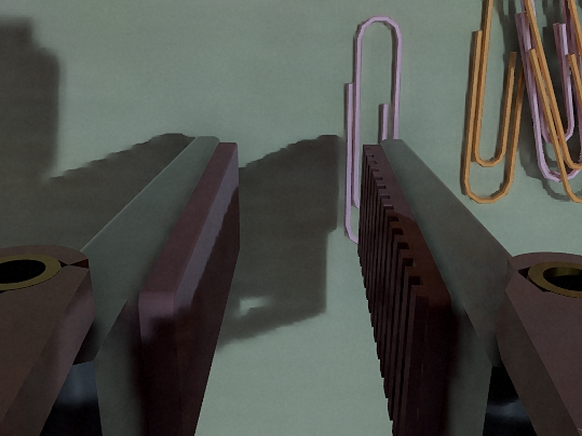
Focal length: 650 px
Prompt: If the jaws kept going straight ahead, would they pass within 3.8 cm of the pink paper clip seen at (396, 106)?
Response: Yes.

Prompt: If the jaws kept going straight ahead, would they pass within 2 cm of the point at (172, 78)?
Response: No.

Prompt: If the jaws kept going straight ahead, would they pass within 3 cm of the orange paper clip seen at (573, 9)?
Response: No.

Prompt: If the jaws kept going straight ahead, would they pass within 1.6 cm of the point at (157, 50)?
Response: No.

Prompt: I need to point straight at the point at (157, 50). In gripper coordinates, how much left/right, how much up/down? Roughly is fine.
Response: Left by 3 cm; up by 2 cm.

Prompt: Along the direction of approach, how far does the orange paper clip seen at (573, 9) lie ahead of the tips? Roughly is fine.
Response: 2 cm.

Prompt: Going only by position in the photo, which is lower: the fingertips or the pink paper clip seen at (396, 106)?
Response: The fingertips.

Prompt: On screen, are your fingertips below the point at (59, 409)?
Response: No.

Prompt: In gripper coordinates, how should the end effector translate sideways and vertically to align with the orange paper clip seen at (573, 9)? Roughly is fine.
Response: Right by 5 cm; up by 3 cm.

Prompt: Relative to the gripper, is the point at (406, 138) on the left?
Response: No.

